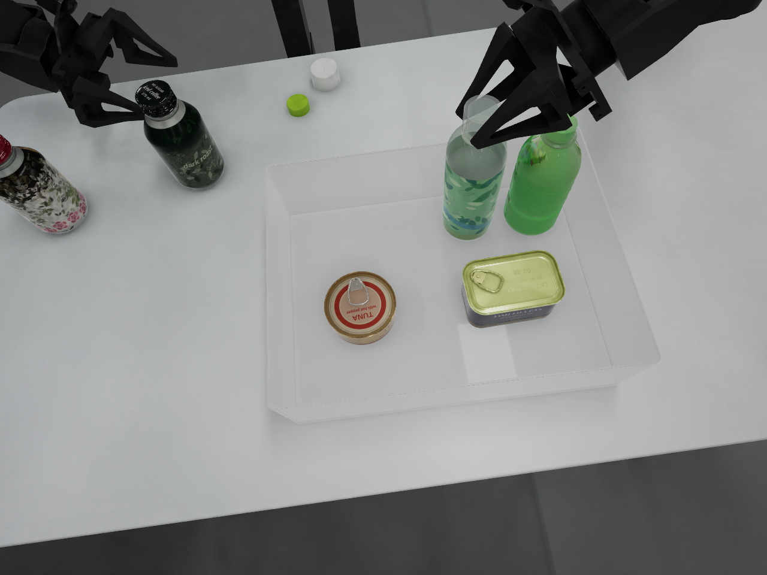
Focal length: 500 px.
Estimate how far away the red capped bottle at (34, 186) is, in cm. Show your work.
True span ≈ 10.9 cm
Edge pixels: (2, 162), (81, 222)
Span in pixels = √((81 - 2)² + (222 - 162)²) = 99 px
Depth = focal length × true span / span in pixels = 500 × 10.9 / 99 = 55.1 cm
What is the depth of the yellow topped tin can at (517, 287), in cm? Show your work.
True span ≈ 10.3 cm
Edge pixels: (461, 296), (563, 280)
Span in pixels = √((563 - 461)² + (296 - 280)²) = 103 px
Depth = focal length × true span / span in pixels = 500 × 10.3 / 103 = 50.0 cm
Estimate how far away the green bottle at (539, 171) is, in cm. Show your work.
True span ≈ 5.9 cm
Edge pixels: (516, 164), (573, 183)
Span in pixels = √((573 - 516)² + (183 - 164)²) = 60 px
Depth = focal length × true span / span in pixels = 500 × 5.9 / 60 = 49.2 cm
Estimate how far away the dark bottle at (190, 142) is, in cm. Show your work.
True span ≈ 6.4 cm
Edge pixels: (161, 159), (210, 132)
Span in pixels = √((210 - 161)² + (159 - 132)²) = 56 px
Depth = focal length × true span / span in pixels = 500 × 6.4 / 56 = 57.1 cm
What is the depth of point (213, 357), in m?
0.539
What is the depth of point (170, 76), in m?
0.724
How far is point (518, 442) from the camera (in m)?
0.482
